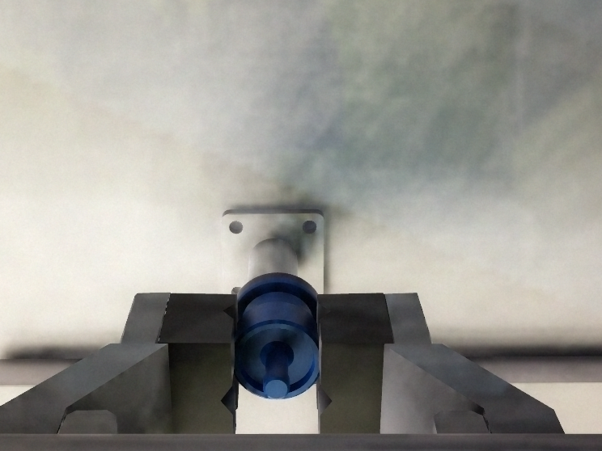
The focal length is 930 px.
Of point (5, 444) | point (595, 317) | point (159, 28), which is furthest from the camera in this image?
point (595, 317)

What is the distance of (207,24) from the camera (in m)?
0.146

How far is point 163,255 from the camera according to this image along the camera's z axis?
0.528ft

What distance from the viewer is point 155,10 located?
0.145m

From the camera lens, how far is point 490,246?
0.161 meters

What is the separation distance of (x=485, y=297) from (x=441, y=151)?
2.9 cm

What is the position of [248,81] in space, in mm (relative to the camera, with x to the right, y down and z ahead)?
(-8, -23, 149)

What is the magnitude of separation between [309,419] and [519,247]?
48 millimetres

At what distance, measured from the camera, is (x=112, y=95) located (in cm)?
15.0

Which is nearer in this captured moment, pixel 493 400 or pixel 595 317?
pixel 493 400

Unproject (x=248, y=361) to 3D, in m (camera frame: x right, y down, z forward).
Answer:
(-0.007, 0.020, 0.133)

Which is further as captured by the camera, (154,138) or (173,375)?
(154,138)

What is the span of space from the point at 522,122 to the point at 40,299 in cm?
8.8

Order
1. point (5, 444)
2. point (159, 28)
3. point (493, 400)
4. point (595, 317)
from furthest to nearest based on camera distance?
1. point (595, 317)
2. point (159, 28)
3. point (493, 400)
4. point (5, 444)

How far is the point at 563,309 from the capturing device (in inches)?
6.55

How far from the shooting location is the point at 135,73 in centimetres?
14.8

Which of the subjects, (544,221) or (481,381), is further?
(544,221)

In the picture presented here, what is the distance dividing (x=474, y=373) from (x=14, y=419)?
0.175 feet

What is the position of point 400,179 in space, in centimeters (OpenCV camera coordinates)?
(1.7, -0.8, 15.6)

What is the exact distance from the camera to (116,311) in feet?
0.542

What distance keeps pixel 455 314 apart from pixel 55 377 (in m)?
0.080

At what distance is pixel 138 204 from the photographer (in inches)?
6.19
